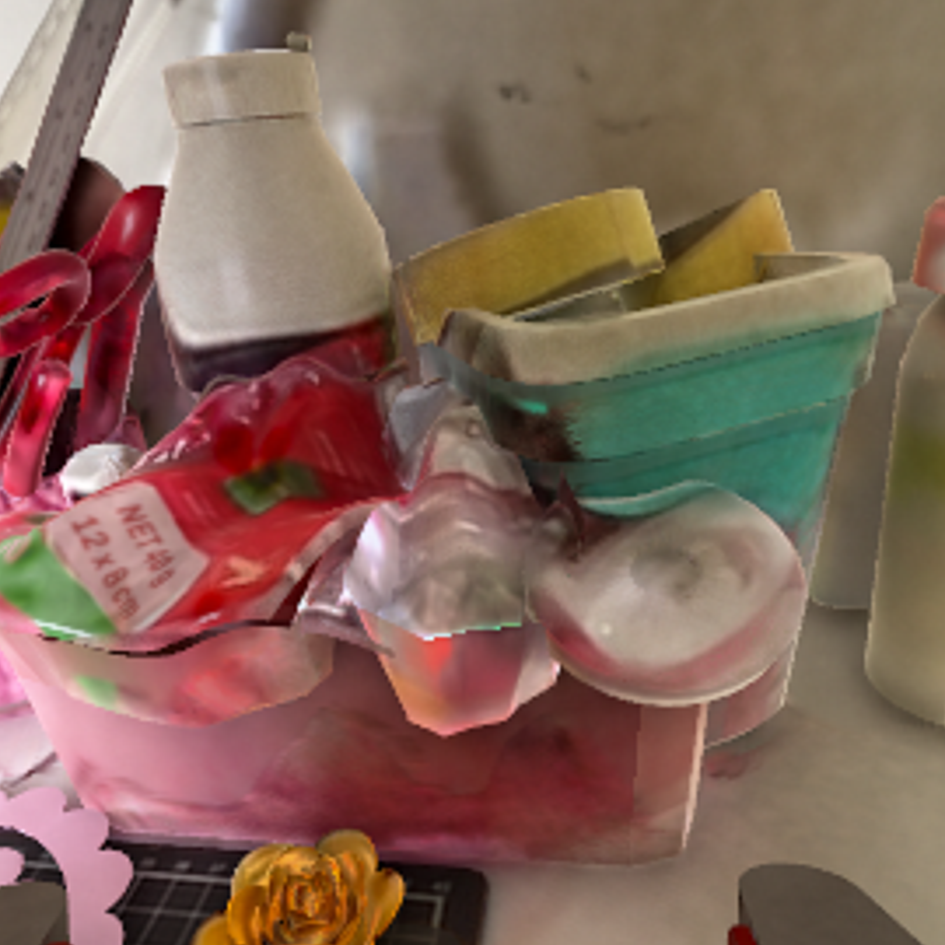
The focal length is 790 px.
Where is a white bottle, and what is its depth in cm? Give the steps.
Pixel: (274, 295)
Edges: (259, 119), (283, 359)
Apparent size = sqrt((283 - 259)^2 + (359 - 119)^2) = 241 px
Physical size: about 5.9 cm
Depth = focal length * physical size / apparent size = 790 * 5.9 / 241 = 19.3 cm
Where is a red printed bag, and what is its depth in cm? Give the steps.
Pixel: (250, 512)
Edges: (144, 455), (291, 699)
Apparent size = sqrt((291 - 144)^2 + (699 - 455)^2) = 285 px
Physical size: about 7.0 cm
Depth = focal length * physical size / apparent size = 790 * 7.0 / 285 = 19.4 cm
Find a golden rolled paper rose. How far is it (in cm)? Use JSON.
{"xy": [278, 897], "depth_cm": 18.5}
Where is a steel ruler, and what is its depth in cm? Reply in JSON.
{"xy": [96, 26], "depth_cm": 22.5}
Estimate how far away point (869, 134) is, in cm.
25.9
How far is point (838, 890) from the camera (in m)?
0.125
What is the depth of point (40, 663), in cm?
19.0
